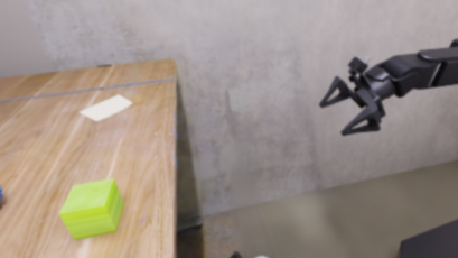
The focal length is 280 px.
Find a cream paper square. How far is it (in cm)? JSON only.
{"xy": [117, 107], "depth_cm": 71.4}
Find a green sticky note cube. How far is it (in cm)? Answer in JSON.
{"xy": [86, 212], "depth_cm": 35.9}
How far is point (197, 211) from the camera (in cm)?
146.0
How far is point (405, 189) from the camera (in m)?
1.60
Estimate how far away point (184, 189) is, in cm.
137.1
